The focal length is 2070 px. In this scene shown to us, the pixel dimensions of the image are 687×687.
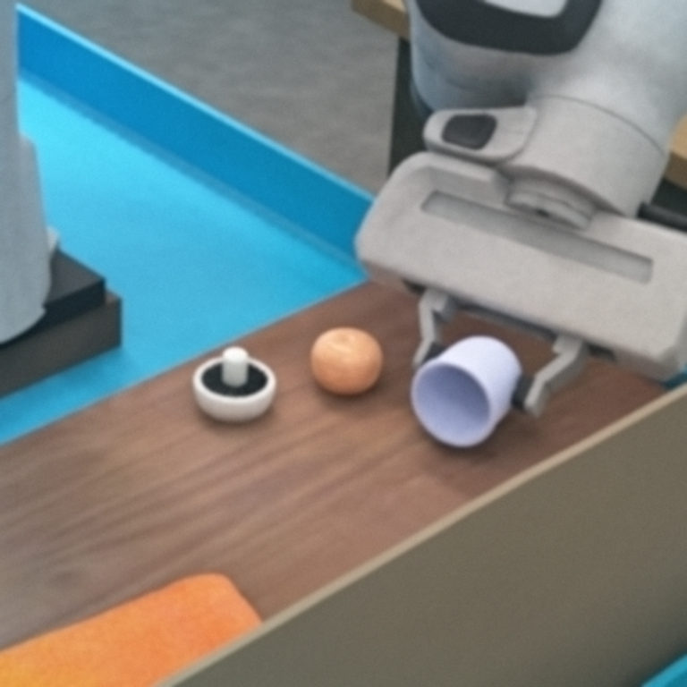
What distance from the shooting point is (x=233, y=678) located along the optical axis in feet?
2.50

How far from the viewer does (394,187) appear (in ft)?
3.90

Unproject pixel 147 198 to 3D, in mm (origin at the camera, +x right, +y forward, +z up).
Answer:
(-139, 1460, 103)

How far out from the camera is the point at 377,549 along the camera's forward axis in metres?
1.08

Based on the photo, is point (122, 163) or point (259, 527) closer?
point (259, 527)

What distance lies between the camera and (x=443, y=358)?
1.13 meters

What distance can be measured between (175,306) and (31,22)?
353mm

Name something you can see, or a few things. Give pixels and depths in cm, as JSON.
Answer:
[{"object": "pale lavender cup", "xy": [480, 393], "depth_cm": 117.1}, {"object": "light orange ball", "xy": [360, 360], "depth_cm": 117.7}]

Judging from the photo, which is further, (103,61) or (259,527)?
(103,61)

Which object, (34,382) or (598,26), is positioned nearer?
(598,26)

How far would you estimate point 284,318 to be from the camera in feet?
4.14

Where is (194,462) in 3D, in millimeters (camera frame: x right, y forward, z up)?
(-82, 1132, -65)

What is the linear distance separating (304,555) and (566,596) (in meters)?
0.18

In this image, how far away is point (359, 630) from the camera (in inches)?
32.02

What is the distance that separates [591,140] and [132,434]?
302 mm

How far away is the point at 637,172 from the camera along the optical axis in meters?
1.15

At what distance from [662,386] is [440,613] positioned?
0.41 m

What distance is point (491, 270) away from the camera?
1156 millimetres
